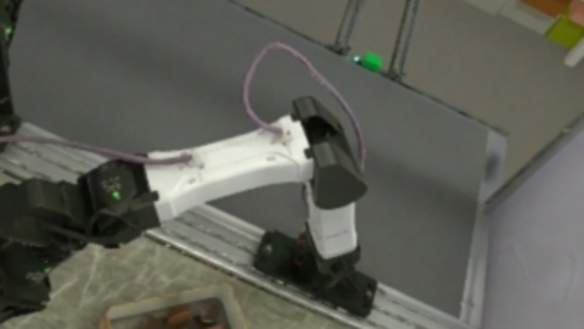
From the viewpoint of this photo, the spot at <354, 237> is 3.9 feet away.
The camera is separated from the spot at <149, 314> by 4.0 feet.
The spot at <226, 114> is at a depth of 4.8 feet.
